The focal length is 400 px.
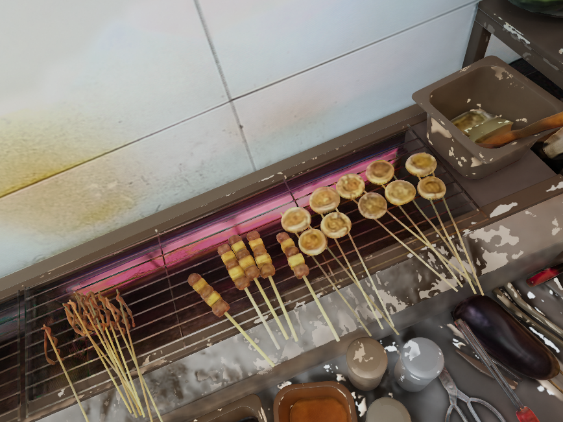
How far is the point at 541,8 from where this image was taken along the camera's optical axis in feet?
1.959

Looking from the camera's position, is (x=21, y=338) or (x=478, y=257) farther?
(x=21, y=338)

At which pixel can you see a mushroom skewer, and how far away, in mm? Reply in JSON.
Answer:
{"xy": [423, 163], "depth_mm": 656}

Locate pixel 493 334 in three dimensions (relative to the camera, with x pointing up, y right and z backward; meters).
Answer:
(-0.213, 0.367, -0.709)

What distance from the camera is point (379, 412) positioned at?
57.6 centimetres

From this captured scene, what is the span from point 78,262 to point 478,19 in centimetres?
82.4

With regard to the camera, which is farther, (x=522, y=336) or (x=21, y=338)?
(x=21, y=338)

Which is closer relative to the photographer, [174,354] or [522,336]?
[174,354]

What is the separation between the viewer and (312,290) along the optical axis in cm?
58.0

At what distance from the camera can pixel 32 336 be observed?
0.639m

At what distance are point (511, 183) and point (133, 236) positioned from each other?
64.5 centimetres

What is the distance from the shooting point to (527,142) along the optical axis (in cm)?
57.0

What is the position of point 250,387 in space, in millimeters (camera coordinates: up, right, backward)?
(-297, -54, -673)

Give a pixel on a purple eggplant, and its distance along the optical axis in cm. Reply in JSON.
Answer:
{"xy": [481, 312], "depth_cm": 72.5}

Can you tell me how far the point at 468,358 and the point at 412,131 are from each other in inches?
16.31

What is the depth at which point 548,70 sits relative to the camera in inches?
24.10

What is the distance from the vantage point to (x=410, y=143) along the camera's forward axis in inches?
29.59

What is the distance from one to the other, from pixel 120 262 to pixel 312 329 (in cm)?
37.9

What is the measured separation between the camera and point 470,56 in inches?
30.02
